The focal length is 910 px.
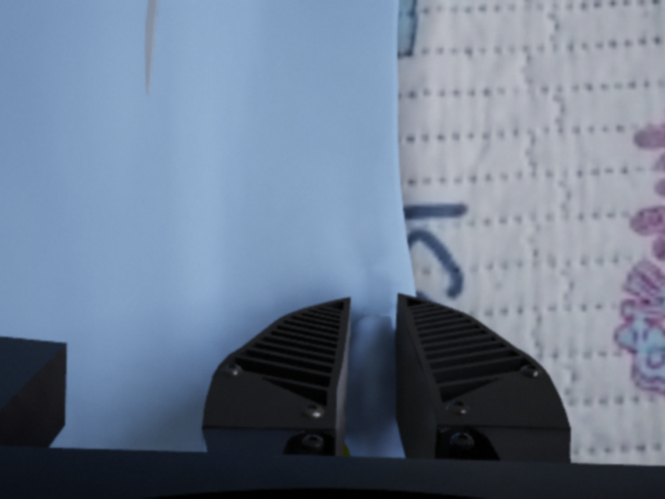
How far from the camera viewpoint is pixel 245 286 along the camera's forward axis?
0.228 metres

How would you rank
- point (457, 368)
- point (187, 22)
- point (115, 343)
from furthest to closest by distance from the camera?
point (187, 22)
point (115, 343)
point (457, 368)

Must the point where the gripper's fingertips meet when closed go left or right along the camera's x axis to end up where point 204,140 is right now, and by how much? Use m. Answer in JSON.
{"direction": "left", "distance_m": 0.043}

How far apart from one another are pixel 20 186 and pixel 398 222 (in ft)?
0.310

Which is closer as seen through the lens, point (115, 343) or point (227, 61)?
point (115, 343)

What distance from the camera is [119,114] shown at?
0.232 meters

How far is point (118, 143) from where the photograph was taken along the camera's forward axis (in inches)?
9.07

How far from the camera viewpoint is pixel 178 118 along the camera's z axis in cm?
23.5

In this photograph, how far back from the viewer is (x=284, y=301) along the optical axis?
0.738 ft

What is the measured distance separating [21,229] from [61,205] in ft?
0.037

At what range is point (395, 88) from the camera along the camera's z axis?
244 mm

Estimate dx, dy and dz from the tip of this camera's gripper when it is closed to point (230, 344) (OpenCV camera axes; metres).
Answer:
(-0.034, 0.000, 0.015)

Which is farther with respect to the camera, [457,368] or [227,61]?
[227,61]

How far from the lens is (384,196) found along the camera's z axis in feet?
0.766

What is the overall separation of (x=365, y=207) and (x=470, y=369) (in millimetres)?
73

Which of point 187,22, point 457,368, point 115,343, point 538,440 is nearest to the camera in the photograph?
point 538,440

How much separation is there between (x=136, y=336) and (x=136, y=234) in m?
0.025

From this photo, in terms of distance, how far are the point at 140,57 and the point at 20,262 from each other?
0.061 meters

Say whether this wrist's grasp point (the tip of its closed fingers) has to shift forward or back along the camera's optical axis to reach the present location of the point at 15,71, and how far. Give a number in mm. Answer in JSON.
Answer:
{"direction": "forward", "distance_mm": 21}

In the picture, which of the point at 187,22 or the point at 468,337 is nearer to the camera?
the point at 468,337

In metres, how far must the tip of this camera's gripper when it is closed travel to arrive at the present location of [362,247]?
0.029

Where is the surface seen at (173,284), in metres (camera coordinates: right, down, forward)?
(-0.039, 0.009, 0.224)

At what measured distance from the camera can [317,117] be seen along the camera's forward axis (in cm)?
24.3

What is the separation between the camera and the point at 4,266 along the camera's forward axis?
0.222m

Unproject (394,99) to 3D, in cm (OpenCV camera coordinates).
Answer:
(1.7, -4.0, 24.3)

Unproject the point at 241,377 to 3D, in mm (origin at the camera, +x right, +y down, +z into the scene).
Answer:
(-17, 23, 166)

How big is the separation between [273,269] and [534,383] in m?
0.084
